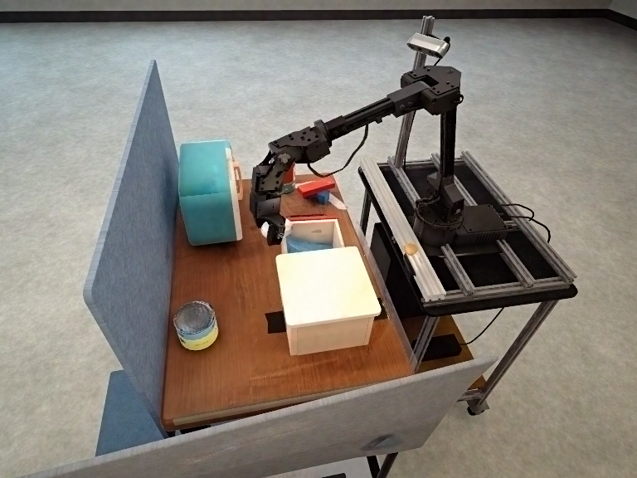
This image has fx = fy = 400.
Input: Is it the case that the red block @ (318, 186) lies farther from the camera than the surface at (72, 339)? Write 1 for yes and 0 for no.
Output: 0
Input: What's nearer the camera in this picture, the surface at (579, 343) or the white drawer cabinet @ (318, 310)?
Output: The white drawer cabinet @ (318, 310).
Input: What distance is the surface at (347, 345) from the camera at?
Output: 66.9 centimeters.
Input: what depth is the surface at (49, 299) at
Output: It's 151.8 centimeters away.
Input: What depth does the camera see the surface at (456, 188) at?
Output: The depth is 77.6 centimeters.
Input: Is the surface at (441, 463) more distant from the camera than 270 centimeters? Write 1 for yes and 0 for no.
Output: 0
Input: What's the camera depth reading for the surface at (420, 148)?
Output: About 247.5 centimeters from the camera.
